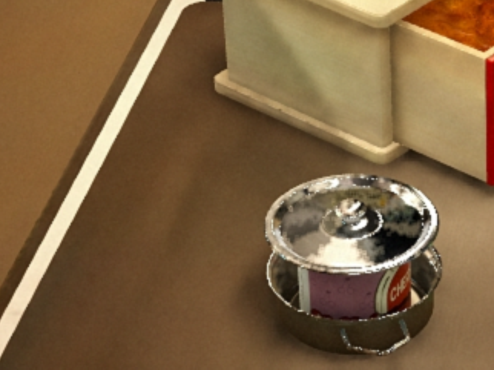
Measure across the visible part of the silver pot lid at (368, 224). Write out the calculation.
Actual size ≈ 9.8 cm
Edges: (263, 224), (438, 224)
Size in pixels = 438 - 263 = 175 px
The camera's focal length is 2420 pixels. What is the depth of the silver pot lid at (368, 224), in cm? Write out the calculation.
Distance from the camera = focal length × actual size / size in pixels = 2420 × 9.8 / 175 = 135.5 cm
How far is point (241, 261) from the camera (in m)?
1.441
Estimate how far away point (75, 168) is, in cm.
132.2
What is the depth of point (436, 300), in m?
1.396
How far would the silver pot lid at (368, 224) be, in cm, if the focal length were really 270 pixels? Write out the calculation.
Distance from the camera = focal length × actual size / size in pixels = 270 × 9.8 / 175 = 15.1 cm
